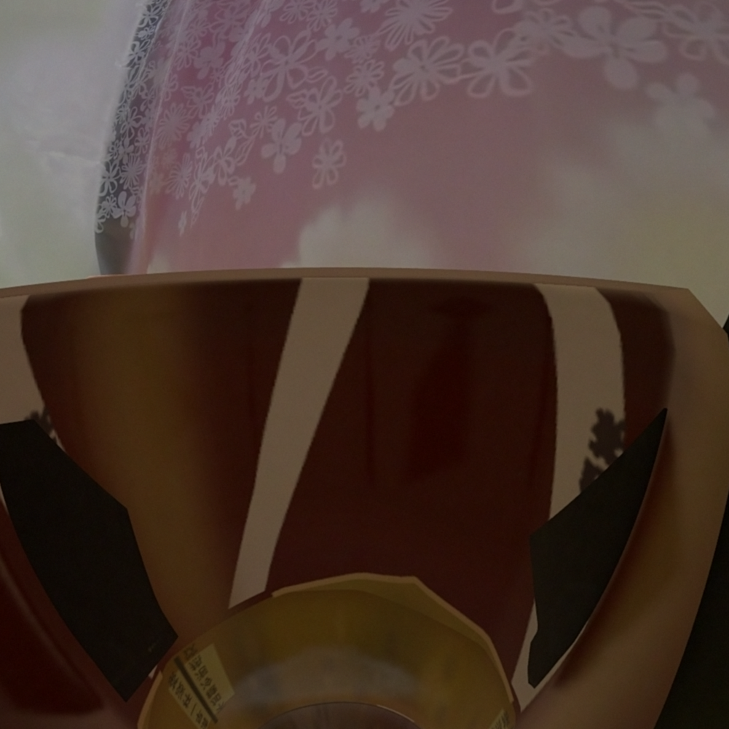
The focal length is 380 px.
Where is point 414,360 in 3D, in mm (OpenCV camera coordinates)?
(8, -1, 63)

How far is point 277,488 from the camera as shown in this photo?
7.3 centimetres

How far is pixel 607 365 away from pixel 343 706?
0.442 ft

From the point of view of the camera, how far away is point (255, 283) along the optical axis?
6.1cm

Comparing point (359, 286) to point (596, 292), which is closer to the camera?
point (596, 292)

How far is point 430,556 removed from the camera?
68mm

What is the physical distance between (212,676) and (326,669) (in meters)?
0.039

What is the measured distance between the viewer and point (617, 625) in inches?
0.78

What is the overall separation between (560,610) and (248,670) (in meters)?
0.081

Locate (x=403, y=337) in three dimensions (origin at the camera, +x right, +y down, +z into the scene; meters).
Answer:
(0.006, -0.005, 0.063)

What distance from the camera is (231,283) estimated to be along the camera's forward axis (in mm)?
58

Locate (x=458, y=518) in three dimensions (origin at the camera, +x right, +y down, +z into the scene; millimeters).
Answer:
(17, 27, 62)

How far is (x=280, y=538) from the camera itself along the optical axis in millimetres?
75

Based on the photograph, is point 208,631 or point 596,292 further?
point 208,631

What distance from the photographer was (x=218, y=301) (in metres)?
0.058

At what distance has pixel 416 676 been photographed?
0.078m

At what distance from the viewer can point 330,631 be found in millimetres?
83

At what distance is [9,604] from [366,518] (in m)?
0.067

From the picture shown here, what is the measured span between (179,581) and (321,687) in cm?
7.3

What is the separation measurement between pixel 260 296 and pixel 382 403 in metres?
0.029

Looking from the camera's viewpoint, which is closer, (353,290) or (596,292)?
(596,292)
